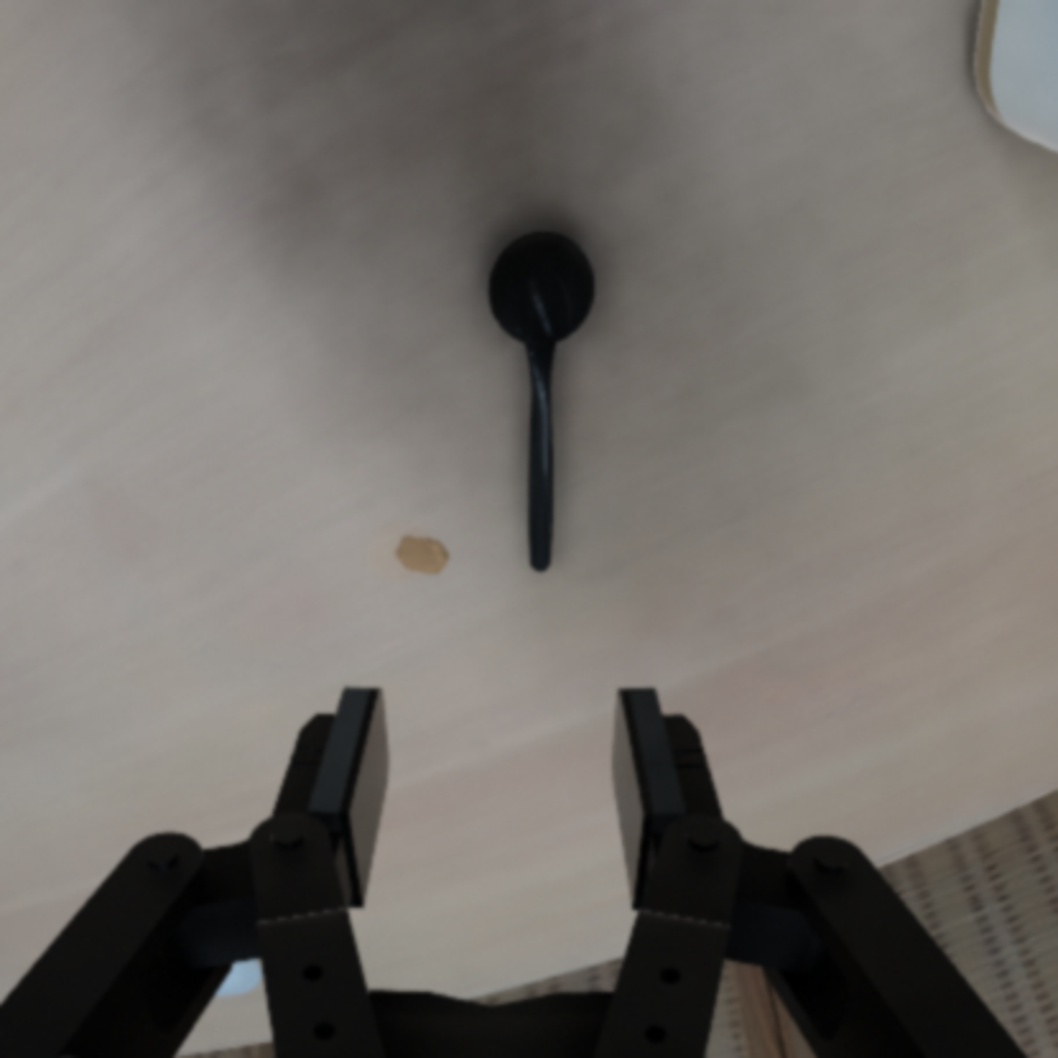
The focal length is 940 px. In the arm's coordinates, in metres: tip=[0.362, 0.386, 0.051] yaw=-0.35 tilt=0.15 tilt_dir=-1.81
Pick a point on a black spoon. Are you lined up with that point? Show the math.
Black spoon: at (526, 299)
Going straight down, the gripper lands at: (498, 411)
Gap right in the image ≈ 0.009 m
Gap up in the image ≈ 0.037 m
Image right, in the arm's axes = (cos(yaw), sin(yaw)) = (cos(-0.35), sin(-0.35)) = (0.939, -0.343)
Image up, in the arm's axes = (-sin(yaw), cos(yaw)) = (0.343, 0.939)
Move = gap right × image right + gap up × image up = 0.009 × (0.939, -0.343) + 0.037 × (0.343, 0.939) = (0.021, 0.032) m
Goal = tip + move = (0.362, 0.386) + (0.021, 0.032) = (0.383, 0.418) m
Distance to move = √(0.021² + 0.032²) = 0.038 m
Lined up (within 0.02 m)? 0.038 ≥ 0.02, so no
